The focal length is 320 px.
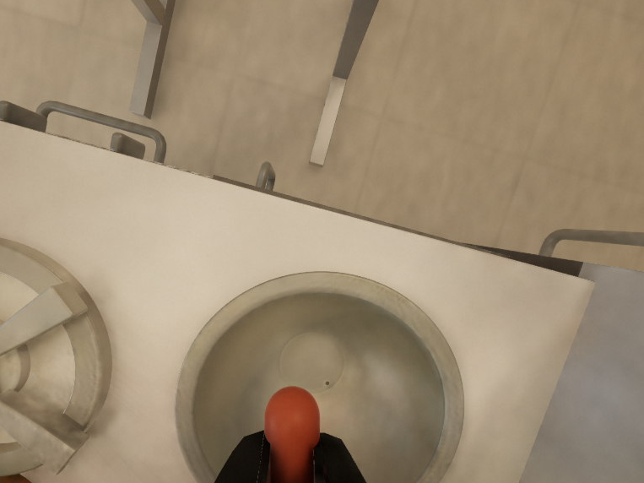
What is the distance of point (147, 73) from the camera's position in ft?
1.915

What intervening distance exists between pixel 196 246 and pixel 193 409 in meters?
0.091

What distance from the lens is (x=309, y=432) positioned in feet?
0.369

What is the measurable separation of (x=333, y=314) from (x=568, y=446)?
5.52 inches

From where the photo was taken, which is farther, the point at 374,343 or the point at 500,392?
the point at 374,343

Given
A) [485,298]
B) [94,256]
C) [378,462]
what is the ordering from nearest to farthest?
[94,256] < [485,298] < [378,462]

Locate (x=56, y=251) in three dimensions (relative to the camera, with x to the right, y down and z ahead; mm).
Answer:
(-141, 6, 154)

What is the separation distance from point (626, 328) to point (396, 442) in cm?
13.9

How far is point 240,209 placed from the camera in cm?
16.2

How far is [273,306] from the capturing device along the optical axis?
7.90 inches

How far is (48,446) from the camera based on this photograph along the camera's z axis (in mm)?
139

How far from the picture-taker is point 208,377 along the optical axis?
18.1cm

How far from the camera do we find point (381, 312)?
192 mm

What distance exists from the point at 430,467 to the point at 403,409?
3.4 centimetres

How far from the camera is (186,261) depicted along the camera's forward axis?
16.1 centimetres

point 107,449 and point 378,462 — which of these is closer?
point 107,449

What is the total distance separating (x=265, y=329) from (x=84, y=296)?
0.359 feet

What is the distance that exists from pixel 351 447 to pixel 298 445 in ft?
0.427

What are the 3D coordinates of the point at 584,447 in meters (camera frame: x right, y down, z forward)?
(0.128, 0.102, 0.163)

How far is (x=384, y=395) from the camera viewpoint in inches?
8.72

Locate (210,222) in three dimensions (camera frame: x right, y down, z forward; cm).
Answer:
(-5.9, -0.9, 16.1)

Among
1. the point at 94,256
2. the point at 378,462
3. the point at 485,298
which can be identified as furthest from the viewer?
the point at 378,462
